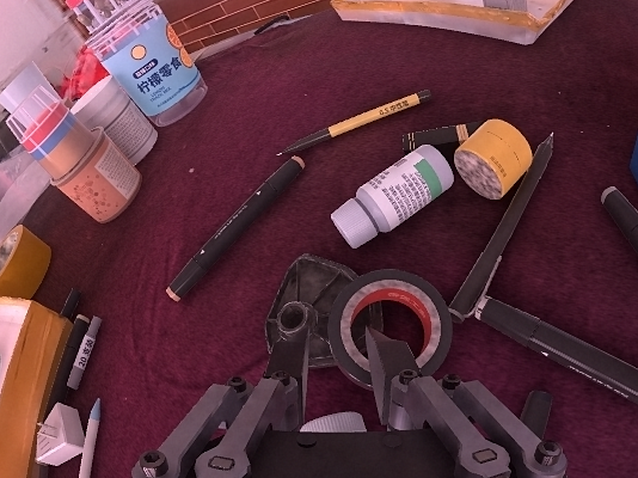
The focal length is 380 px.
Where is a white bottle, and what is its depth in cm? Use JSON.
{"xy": [418, 184], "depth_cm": 21.9}
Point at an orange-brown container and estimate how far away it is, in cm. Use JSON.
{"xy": [100, 173], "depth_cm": 35.6}
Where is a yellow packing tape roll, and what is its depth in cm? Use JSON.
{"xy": [17, 269], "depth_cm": 36.3}
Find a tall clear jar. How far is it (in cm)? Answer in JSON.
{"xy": [177, 81], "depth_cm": 44.1}
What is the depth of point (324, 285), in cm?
22.3
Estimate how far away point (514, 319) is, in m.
0.164
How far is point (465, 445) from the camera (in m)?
0.066
